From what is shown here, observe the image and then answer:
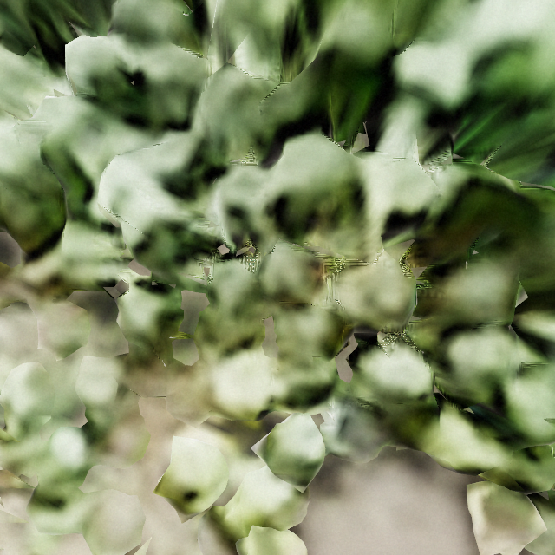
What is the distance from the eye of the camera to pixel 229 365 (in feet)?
0.333

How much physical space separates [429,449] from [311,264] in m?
0.040

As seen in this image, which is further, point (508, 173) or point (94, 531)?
point (94, 531)

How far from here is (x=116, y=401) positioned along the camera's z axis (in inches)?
4.08

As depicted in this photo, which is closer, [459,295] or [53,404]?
[459,295]

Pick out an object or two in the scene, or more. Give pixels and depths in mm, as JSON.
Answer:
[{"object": "pale angular chunk", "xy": [496, 523], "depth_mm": 95}]

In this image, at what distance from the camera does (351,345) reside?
106mm

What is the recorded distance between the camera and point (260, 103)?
0.085 meters

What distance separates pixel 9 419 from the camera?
106 millimetres

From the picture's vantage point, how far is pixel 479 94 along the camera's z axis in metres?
0.065

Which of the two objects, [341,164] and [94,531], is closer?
[341,164]

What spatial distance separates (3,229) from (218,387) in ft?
0.169

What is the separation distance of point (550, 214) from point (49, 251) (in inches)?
3.31

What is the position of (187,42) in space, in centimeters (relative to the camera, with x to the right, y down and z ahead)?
(-1.6, -4.1, 9.5)

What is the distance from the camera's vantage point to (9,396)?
0.104m

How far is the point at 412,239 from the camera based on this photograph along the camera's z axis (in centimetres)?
8.7

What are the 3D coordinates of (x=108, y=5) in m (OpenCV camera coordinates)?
(-0.028, -0.046, 0.092)
